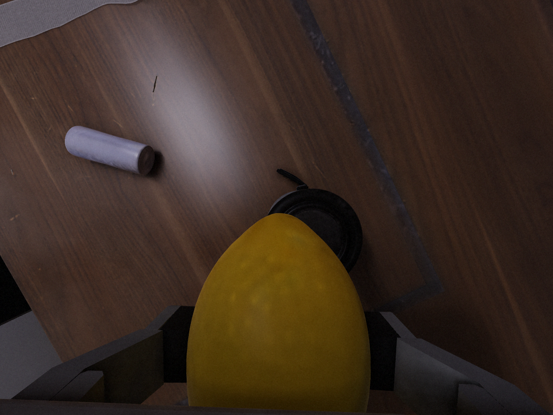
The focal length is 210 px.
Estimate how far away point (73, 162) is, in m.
0.258
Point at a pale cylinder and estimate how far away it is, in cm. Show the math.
Pixel: (87, 140)
Edges: (105, 164), (113, 135)
Span in the image = sqrt((113 - 105)**2 + (164 - 135)**2) = 30 px
True span ~ 3.3 cm
Depth = focal length * true span / span in the image = 210 * 3.3 / 30 = 23.1 cm
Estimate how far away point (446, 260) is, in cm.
26.4
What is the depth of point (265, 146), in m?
0.256
